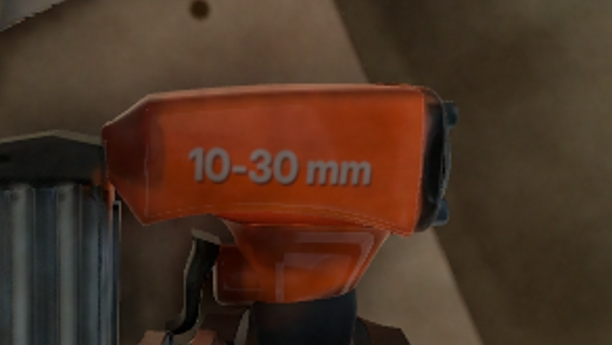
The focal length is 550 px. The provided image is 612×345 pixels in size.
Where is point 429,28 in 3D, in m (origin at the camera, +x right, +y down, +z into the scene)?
(0.070, -0.084, 0.325)

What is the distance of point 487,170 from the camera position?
0.348 m

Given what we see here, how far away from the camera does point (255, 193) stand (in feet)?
0.579

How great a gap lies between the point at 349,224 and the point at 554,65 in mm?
181

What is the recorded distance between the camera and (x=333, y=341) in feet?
0.678

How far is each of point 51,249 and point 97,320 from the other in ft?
0.100

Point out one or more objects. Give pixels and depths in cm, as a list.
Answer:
- orange nail gun (316,228): 18.9 cm

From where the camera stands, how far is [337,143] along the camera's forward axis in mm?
179

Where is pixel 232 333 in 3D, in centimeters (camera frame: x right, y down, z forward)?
(-2.4, 5.0, 17.4)

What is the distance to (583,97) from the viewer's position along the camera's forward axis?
12.11 inches

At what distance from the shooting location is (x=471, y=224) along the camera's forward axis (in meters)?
0.369

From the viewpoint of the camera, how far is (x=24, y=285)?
18.0cm

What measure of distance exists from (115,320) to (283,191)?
0.080 metres

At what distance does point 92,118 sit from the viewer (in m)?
0.208

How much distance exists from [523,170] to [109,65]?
0.803ft
